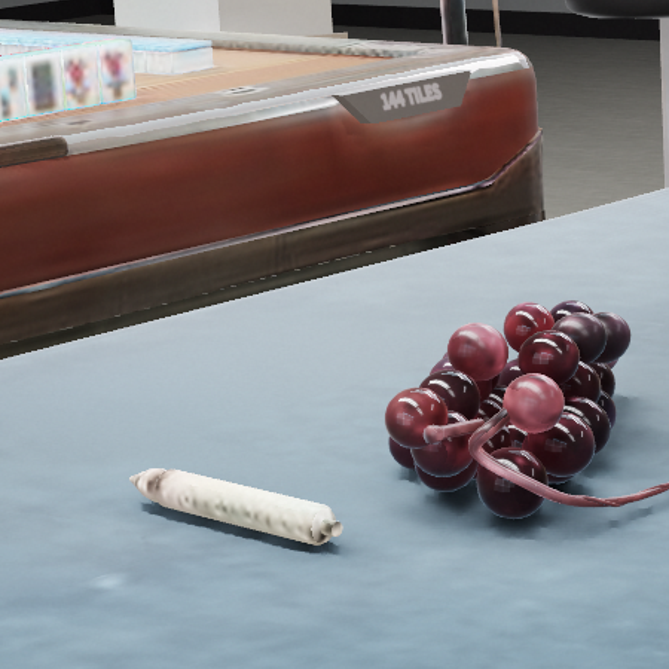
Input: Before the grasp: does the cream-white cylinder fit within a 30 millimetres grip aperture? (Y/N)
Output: Y.
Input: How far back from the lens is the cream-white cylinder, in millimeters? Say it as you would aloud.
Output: Eight hundred one millimetres.
